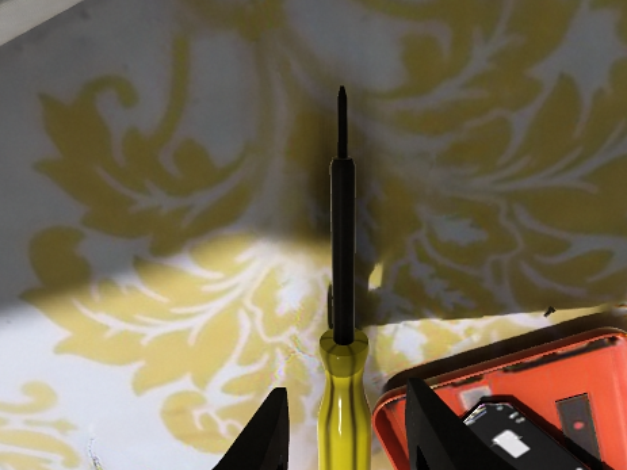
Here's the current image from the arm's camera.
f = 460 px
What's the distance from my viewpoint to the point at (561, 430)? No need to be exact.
about 14 centimetres
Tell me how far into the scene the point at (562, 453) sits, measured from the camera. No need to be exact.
about 14 centimetres
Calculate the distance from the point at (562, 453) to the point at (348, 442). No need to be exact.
about 7 centimetres
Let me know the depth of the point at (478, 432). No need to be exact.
about 14 centimetres
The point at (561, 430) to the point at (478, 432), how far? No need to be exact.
about 3 centimetres
